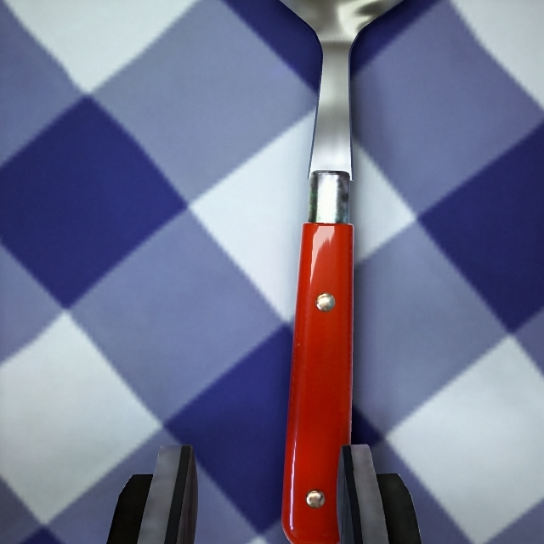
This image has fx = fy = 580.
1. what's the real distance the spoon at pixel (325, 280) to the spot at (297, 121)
4.3 centimetres
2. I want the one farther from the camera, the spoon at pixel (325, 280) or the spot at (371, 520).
The spoon at pixel (325, 280)
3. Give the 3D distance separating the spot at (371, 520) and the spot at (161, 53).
12.3 centimetres
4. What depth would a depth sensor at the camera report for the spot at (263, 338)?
15.9 centimetres
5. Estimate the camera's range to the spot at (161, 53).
15.4 centimetres
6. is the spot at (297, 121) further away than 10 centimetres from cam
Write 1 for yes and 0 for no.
1
